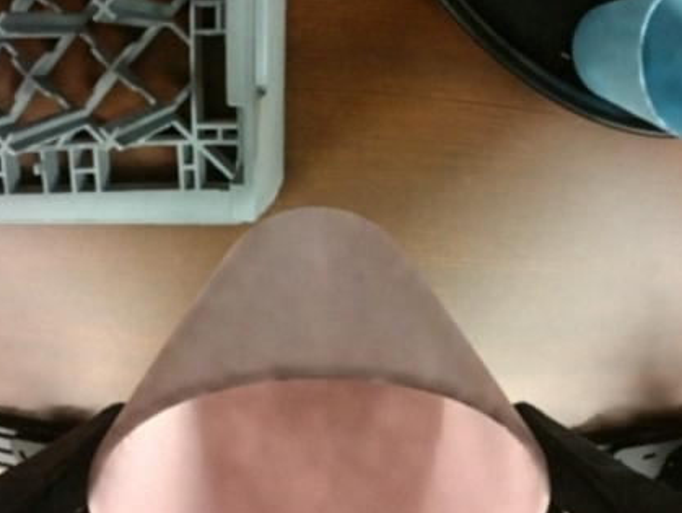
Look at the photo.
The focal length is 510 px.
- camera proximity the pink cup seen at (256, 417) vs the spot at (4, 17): pink cup seen at (256, 417)
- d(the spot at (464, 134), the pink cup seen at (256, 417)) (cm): 21.3
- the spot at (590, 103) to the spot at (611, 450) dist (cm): 28.5
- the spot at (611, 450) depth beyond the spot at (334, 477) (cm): 24.1
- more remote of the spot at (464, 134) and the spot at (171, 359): spot at (464, 134)
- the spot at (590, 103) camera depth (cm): 25.8
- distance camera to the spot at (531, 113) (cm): 28.1
